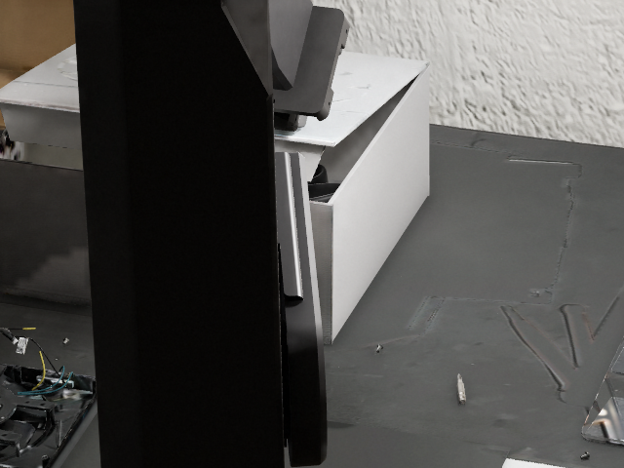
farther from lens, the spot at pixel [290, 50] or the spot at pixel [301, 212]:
The spot at pixel [290, 50]
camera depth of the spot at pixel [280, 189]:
5 ft
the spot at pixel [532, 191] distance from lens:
6 ft
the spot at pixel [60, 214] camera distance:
6 ft
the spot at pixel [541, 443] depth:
6 ft
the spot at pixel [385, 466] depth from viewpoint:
5 ft
